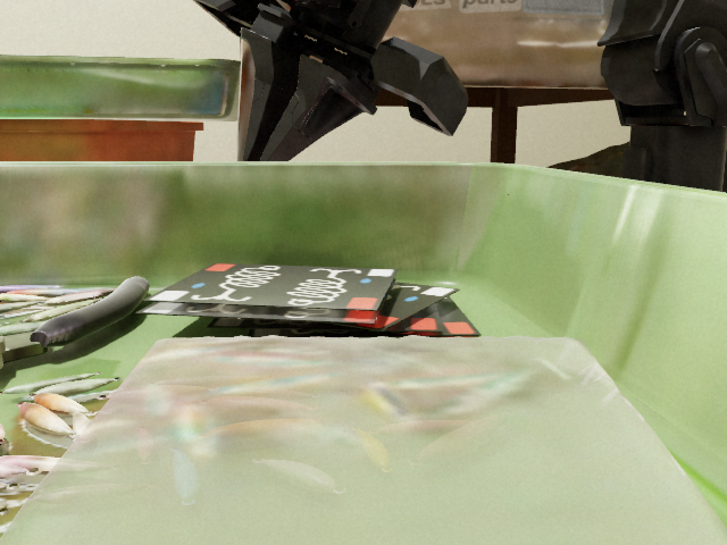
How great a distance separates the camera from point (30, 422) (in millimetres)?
148

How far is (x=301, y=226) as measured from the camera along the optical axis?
0.28 m

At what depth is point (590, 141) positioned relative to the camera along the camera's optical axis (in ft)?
6.24

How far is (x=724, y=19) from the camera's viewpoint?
454 millimetres

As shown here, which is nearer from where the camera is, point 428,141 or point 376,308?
point 376,308

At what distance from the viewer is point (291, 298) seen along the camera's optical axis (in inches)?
8.24

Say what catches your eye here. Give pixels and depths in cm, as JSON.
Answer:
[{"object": "black card", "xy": [270, 292], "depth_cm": 21.6}, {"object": "pliers", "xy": [64, 329], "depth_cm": 19.6}]

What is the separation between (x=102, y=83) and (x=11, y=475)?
606mm

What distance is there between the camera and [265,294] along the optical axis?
0.700 ft

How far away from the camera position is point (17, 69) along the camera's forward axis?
64.8 centimetres

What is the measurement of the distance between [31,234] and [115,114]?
45.0 cm

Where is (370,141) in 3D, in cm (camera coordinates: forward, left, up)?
(180.1, -1.9, 33.0)

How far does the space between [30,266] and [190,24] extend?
1.54m

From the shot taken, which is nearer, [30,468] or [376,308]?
[30,468]

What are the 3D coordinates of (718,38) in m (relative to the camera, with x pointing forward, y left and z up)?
(0.448, -0.222, 0.147)

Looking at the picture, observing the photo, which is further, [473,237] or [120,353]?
[473,237]

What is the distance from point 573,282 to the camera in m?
0.20

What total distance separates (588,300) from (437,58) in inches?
8.67
